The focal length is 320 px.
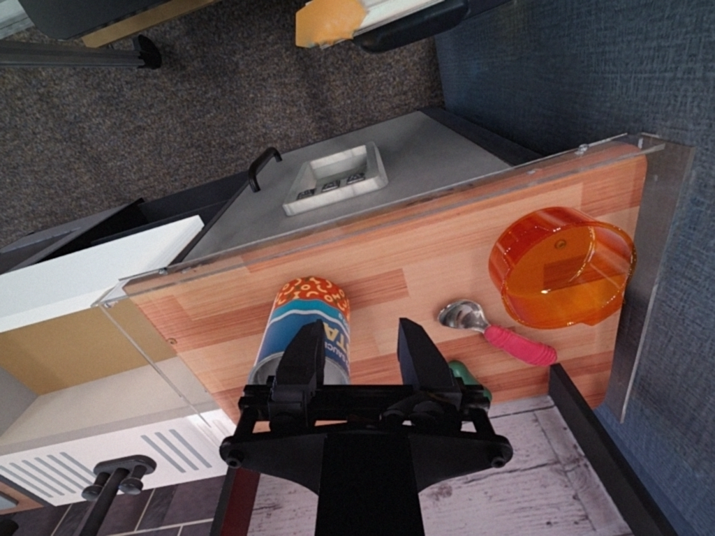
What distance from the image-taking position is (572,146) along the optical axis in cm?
32.9

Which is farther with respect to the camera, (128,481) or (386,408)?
(128,481)

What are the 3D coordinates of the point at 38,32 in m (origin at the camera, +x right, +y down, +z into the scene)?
(-0.585, -0.432, 0.593)

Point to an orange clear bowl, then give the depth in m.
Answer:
(548, 268), 0.254 m

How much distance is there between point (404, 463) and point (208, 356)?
0.255 metres

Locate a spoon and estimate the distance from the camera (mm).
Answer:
(513, 346), 279 mm

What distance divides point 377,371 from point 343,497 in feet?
0.761

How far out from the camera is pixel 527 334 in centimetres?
29.4

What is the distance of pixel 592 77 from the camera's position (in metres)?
0.276

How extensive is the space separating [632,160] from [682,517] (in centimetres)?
39.3

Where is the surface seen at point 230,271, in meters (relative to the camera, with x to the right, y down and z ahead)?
(-0.099, 0.003, 0.252)

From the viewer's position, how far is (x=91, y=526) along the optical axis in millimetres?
334

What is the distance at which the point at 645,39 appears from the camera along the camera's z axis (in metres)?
0.221

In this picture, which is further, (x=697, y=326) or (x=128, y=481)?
(x=128, y=481)

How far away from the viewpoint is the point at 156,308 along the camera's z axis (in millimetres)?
270

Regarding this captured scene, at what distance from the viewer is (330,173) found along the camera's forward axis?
484 mm

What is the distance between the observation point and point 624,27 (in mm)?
234

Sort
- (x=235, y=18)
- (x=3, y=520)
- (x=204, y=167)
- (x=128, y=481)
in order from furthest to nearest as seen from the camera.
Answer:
(x=204, y=167)
(x=235, y=18)
(x=128, y=481)
(x=3, y=520)

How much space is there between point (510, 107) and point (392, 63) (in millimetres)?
310
